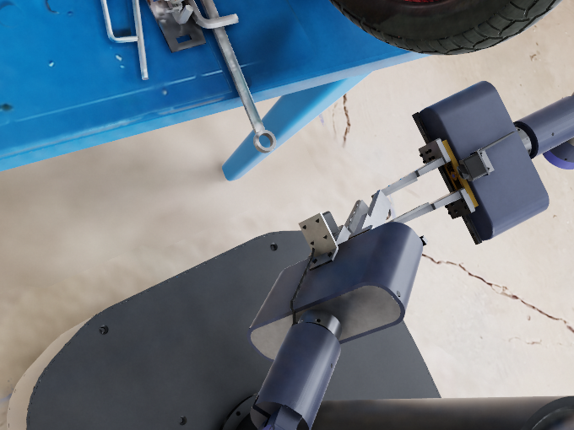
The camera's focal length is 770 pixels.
[request] Report the depth value at the silver wrench at (230, 55). (in centimeters)
[reply] 78.6
[request] Order the spot at pixel (310, 423) and the spot at pixel (185, 424) by distance to the camera: which is closest?
[reply] spot at pixel (310, 423)
[request] Compared with the spot at pixel (343, 86), is the spot at pixel (321, 271) closer to the camera? (yes/no)
[reply] yes
[request] How far is the spot at pixel (165, 386) beyond the spot at pixel (442, 40) as seen from the camera? (in centimeters)
[reply] 34.3
[request] I want to know how far the spot at pixel (245, 378) is from the camera. (in centimeters)
[reply] 109.2
[request] Let me check the distance from the spot at pixel (185, 424) to the spot at pixel (310, 423). (in centimeters)
[reply] 51.8
